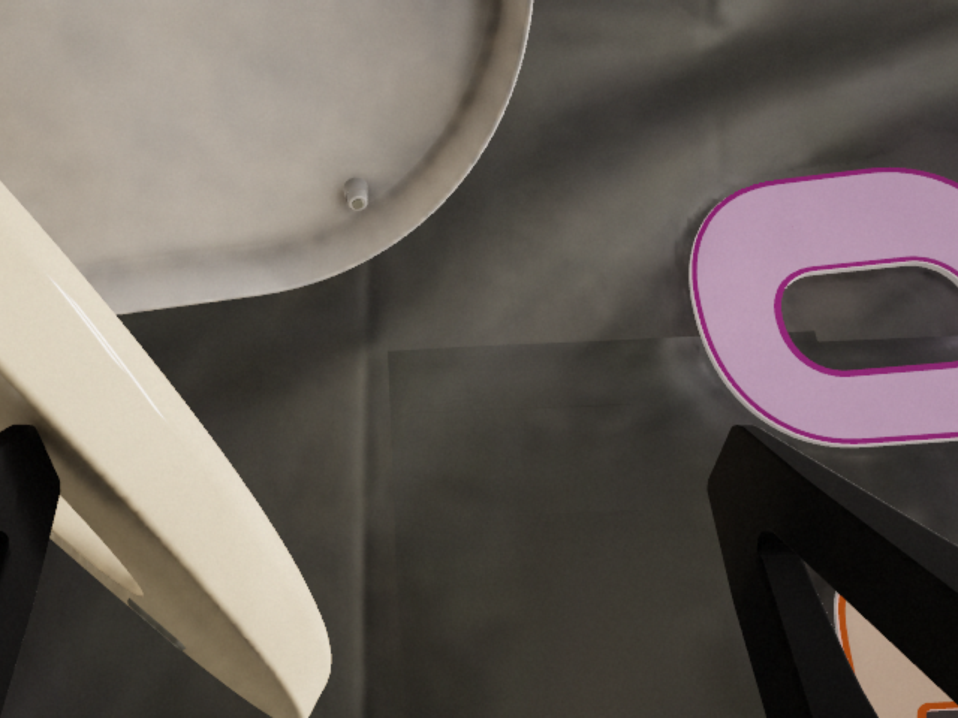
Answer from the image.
Figure out whether the spot at (354, 33) lies left or right of the hand. -> left
Figure out whether the spot at (84, 305) lies left or right of the hand. -> left
How far forward, along the gripper's axis, is the spot at (354, 33) from the tips of the jaws (centimetres)? Number only. -> 31.0
What is the forward (approach-axis) distance from the jaw tips to the spot at (84, 305) (centimetres)? Number only. -> 0.6
